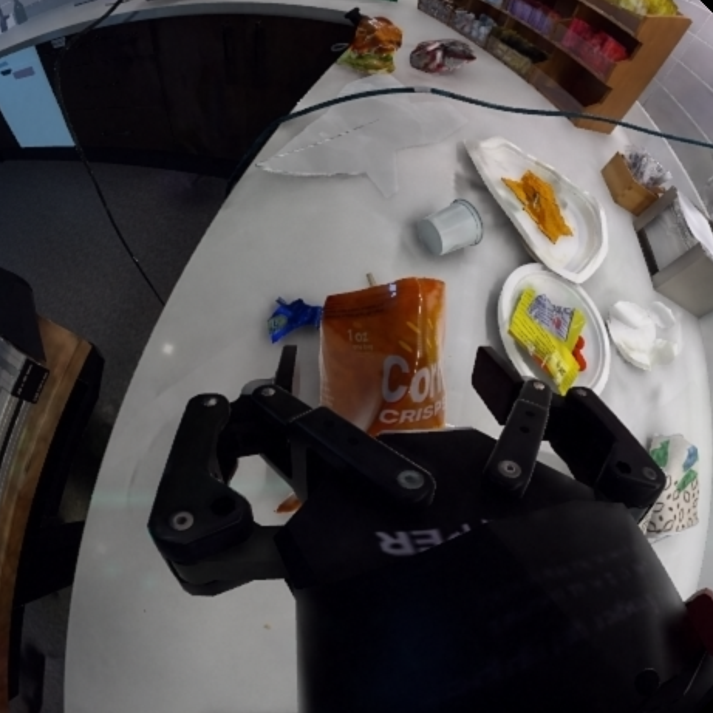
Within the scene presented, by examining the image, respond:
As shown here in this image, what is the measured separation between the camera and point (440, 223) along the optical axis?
0.929 ft

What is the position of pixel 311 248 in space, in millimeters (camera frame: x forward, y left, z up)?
(297, 39, 96)

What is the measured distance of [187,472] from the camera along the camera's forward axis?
7.4cm

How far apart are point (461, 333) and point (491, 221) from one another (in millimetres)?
154

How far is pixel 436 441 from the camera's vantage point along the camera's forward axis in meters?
0.095

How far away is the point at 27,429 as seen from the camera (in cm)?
23.3

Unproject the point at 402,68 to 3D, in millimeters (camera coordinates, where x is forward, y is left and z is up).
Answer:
(463, -88, 507)

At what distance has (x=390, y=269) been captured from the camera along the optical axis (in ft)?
0.993

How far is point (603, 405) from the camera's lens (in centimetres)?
10.6

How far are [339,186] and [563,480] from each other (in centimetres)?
33.3

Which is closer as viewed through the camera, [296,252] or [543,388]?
[543,388]

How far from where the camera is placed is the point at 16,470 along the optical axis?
21.6cm

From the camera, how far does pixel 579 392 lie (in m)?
0.115

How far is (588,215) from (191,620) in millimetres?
610

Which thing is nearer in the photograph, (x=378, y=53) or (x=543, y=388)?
(x=543, y=388)

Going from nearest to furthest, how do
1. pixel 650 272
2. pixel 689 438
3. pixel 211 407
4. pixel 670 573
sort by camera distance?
pixel 211 407
pixel 670 573
pixel 689 438
pixel 650 272

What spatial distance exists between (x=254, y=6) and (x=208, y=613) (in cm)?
121.3
